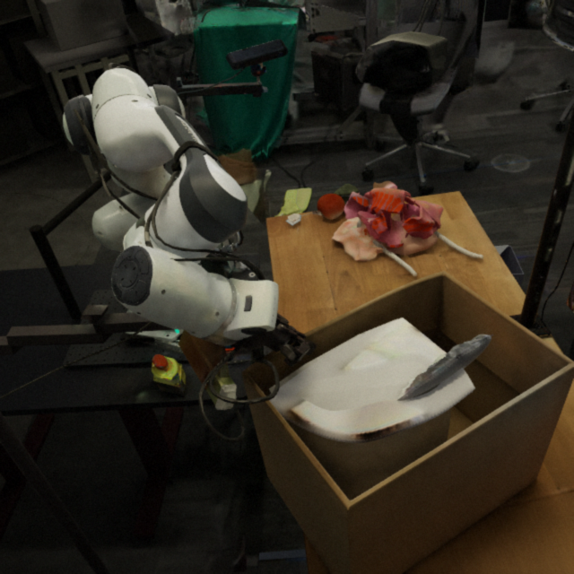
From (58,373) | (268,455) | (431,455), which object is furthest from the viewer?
(58,373)

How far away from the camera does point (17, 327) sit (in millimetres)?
1053

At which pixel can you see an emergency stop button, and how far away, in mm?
[165,380], 1362 mm

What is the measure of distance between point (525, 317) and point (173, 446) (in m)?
1.42

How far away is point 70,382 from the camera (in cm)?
148.5

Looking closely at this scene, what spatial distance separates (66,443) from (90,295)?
825 millimetres

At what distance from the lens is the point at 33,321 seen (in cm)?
168.9

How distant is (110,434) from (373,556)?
1685 mm

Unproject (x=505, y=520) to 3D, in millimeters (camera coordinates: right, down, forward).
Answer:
(370, 395, 969)

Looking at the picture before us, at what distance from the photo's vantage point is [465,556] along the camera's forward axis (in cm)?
93.1

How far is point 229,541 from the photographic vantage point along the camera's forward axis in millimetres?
1897

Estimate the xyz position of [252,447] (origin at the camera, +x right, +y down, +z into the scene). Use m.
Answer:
(-0.130, 0.605, 2.162)

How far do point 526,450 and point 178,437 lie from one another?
158.4 cm

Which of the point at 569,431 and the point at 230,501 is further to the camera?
the point at 230,501

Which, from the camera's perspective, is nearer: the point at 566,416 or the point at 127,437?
the point at 566,416

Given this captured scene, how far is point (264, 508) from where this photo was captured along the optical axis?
1973mm

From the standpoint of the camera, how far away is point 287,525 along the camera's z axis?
1918mm

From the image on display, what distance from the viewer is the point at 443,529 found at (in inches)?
35.66
